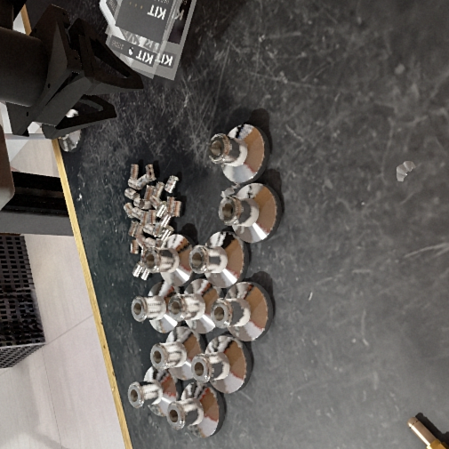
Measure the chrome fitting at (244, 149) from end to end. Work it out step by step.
Real span ≈ 5.6 cm
Edges: (222, 169), (264, 132)
Span in the image = sqrt((264 - 222)^2 + (169 - 132)^2) = 56 px
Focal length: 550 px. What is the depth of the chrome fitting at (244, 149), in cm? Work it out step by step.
Depth = focal length * real span / span in the image = 550 * 5.6 / 56 = 55.0 cm
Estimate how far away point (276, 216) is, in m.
0.503
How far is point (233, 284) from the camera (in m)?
0.538
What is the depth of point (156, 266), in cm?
56.3
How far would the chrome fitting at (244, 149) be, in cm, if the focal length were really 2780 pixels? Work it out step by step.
Depth = focal length * real span / span in the image = 2780 * 5.6 / 56 = 278.0 cm
